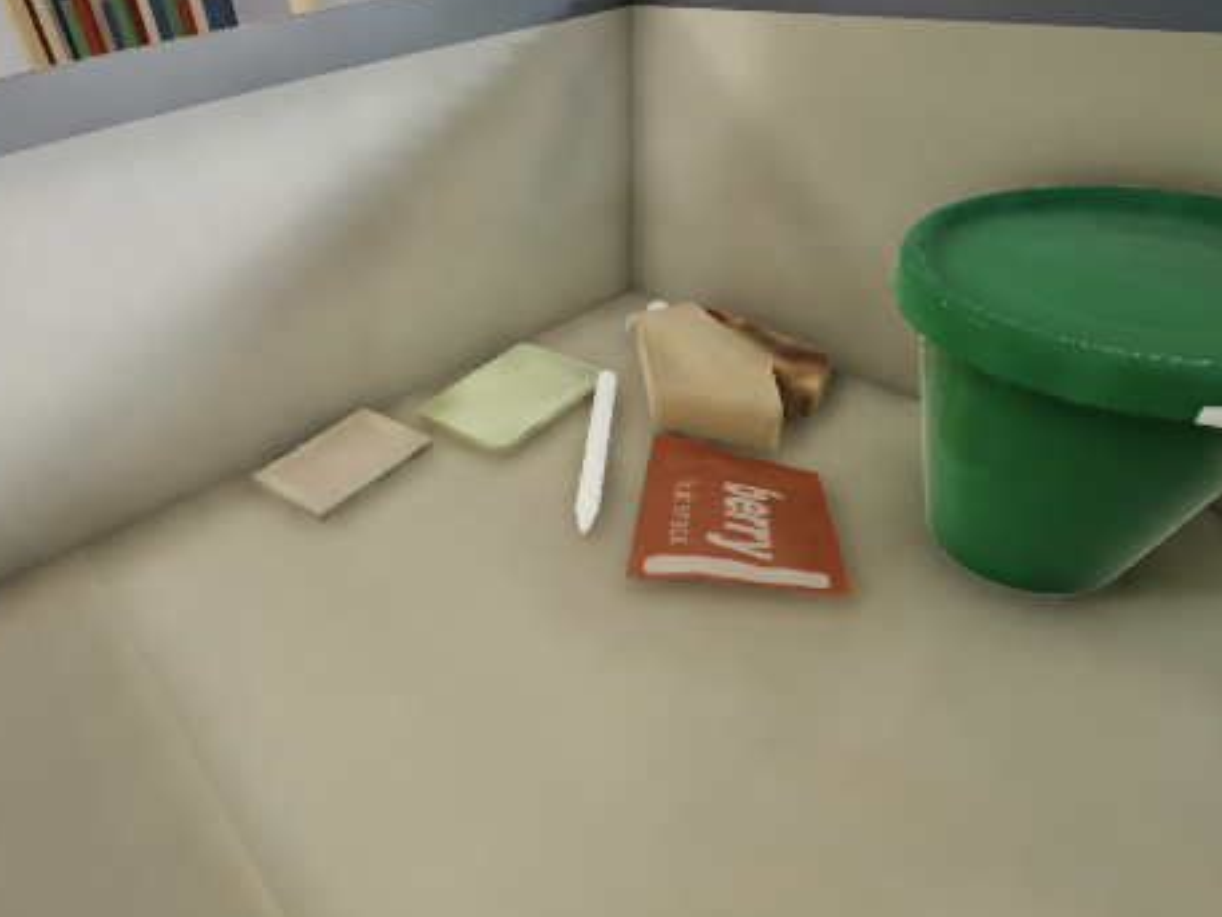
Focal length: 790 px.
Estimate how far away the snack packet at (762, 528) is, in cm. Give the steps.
Actual size: about 5.2 cm
Edge pixels: (639, 504), (839, 543)
Size in the image = sqrt((839 - 639)^2 + (543 - 504)^2) = 204 px
Distance = focal length * actual size / size in the image = 790 * 5.2 / 204 = 20.1 cm
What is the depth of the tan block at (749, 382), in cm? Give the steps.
Actual size: about 5.8 cm
Edge pixels: (639, 355), (817, 400)
Size in the image = sqrt((817 - 639)^2 + (400 - 355)^2) = 184 px
Distance = focal length * actual size / size in the image = 790 * 5.8 / 184 = 24.9 cm
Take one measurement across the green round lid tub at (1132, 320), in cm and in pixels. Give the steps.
Actual size: about 8.6 cm
Edge pixels: (1132, 187), (1132, 564)
Size in the image = 564 - 187 = 377 px
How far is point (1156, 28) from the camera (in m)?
0.168
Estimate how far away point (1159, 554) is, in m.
0.192
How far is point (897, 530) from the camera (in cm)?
20.5
